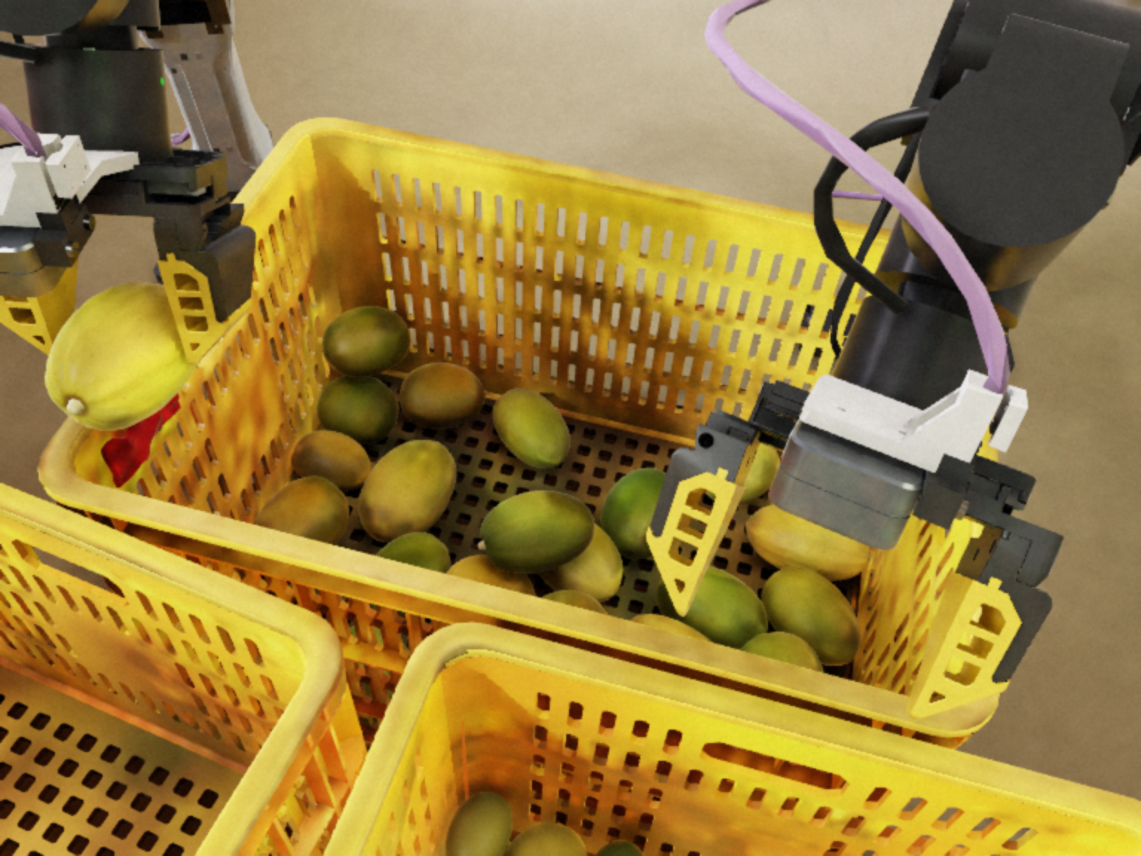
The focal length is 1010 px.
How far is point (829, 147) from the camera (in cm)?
29.3
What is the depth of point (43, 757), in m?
0.682
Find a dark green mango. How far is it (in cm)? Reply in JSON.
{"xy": [507, 537], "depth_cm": 69.4}
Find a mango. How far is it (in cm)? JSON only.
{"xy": [140, 376], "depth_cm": 46.6}
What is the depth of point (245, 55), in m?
1.237
